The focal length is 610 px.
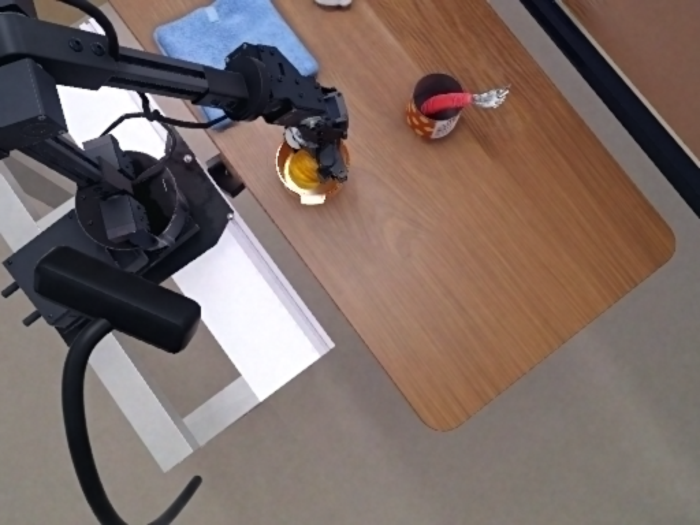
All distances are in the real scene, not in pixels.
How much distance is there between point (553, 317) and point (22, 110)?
23.48 inches

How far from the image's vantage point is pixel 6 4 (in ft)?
1.107

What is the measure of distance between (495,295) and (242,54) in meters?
0.411

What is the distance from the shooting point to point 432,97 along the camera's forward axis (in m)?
0.736

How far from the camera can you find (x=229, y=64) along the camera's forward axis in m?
0.483

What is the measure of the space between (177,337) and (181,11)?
1.878 feet

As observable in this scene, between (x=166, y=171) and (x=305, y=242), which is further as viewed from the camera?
(x=305, y=242)

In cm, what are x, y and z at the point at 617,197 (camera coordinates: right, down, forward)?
(32.8, -8.0, 75.4)

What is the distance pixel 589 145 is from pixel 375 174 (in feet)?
0.886

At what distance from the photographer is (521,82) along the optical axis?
30.44 inches

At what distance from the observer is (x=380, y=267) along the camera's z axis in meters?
0.733

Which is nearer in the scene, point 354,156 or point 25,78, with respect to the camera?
point 25,78

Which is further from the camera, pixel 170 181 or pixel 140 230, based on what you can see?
pixel 170 181

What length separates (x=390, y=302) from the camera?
0.727 m

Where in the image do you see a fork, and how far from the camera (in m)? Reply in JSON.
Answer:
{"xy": [492, 99], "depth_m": 0.675}

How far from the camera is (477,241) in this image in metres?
0.741

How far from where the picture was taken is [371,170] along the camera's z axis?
75.0 centimetres

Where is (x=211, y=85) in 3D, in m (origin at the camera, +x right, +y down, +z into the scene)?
(-0.100, -0.128, 0.445)
